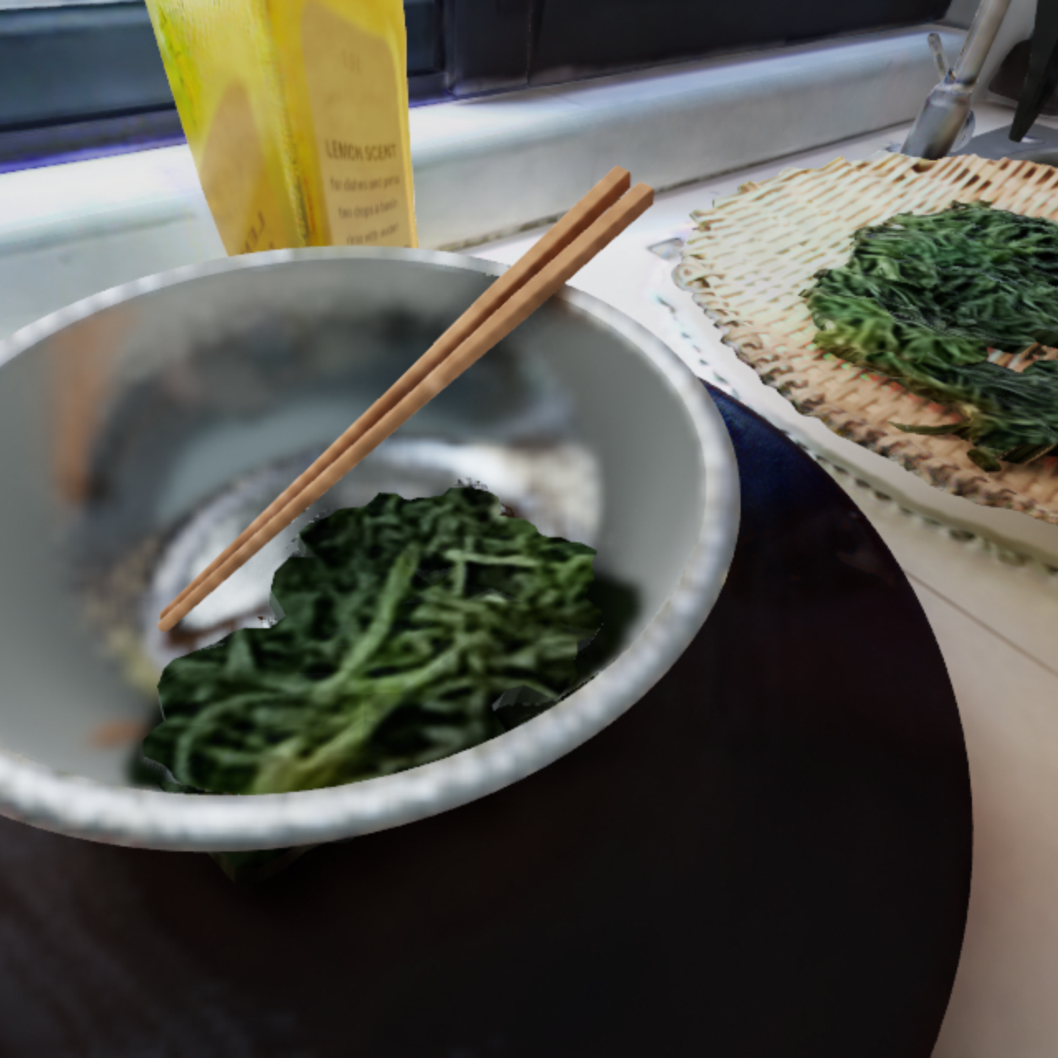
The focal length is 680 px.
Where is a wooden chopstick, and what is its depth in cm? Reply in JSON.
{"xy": [447, 376], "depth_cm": 22.4}
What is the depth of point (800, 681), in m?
0.205
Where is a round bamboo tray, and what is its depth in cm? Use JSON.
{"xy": [731, 283], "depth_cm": 45.6}
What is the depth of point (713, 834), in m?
0.173
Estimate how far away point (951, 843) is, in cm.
17.4
